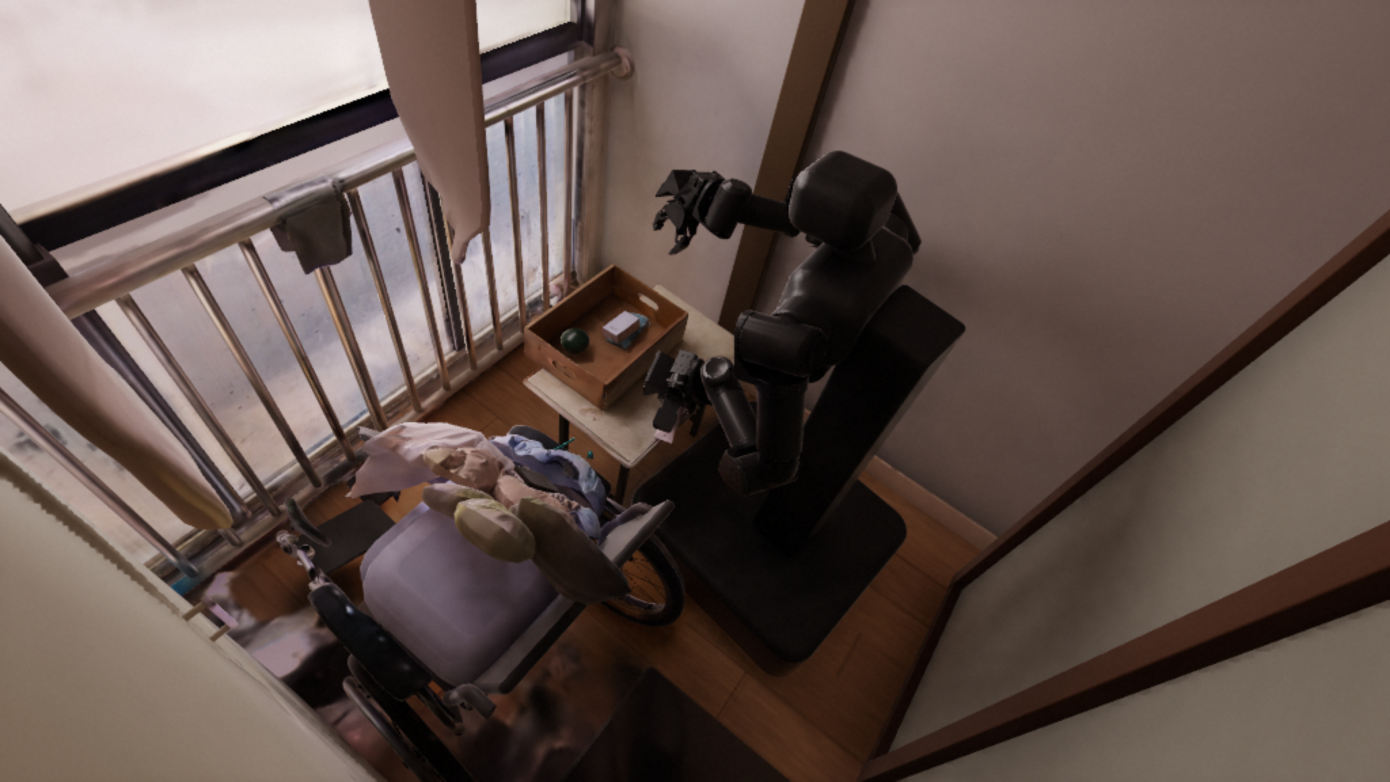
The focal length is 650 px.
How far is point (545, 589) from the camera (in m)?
1.145
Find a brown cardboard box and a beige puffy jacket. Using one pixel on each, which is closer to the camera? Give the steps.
Brown cardboard box: at (591, 378), depth: about 159.1 cm
Beige puffy jacket: at (479, 462), depth: about 113.8 cm
Depths: 113.8 < 159.1
Answer: beige puffy jacket
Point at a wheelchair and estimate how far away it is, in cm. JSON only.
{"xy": [384, 672], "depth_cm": 108.1}
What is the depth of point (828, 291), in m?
1.113
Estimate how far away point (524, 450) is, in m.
1.330
